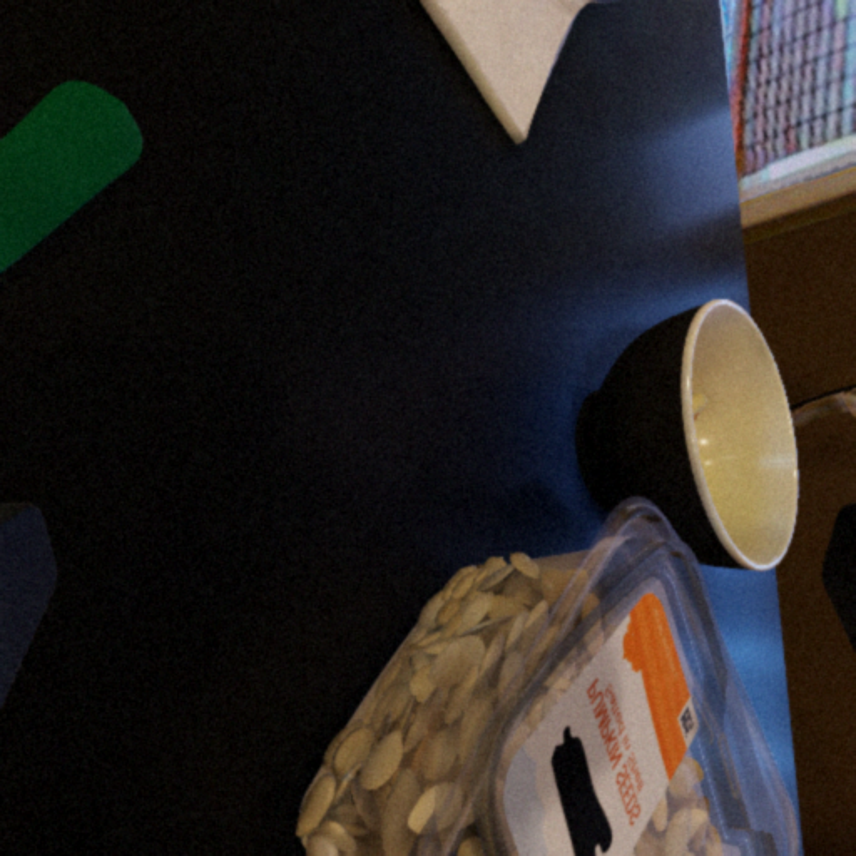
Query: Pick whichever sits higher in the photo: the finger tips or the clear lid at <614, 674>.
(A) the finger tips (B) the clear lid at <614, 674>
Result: A
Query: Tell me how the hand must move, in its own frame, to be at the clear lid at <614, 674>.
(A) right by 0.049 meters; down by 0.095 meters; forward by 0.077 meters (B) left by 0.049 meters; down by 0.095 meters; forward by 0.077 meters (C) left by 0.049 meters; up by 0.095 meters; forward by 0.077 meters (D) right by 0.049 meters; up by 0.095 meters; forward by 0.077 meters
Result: A
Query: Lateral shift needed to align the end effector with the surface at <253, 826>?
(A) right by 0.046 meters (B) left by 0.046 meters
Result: B
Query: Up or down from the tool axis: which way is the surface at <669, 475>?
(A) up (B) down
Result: B
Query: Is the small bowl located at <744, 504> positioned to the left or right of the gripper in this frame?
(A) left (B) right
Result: B
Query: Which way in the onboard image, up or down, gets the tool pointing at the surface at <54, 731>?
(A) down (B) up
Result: A
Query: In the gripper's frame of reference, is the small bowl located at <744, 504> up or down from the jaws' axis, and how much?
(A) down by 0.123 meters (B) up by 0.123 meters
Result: A
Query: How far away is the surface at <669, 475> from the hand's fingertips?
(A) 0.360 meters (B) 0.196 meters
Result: B
